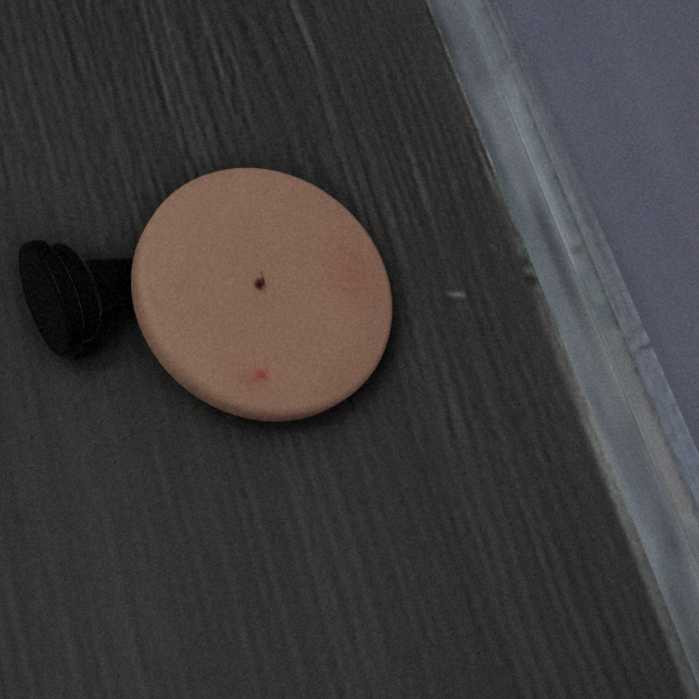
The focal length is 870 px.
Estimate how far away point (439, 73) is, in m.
0.237
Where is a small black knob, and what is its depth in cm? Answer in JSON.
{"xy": [55, 303], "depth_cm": 16.3}
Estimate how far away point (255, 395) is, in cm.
17.0
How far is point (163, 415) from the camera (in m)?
0.179
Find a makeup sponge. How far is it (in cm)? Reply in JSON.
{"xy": [261, 293], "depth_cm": 17.8}
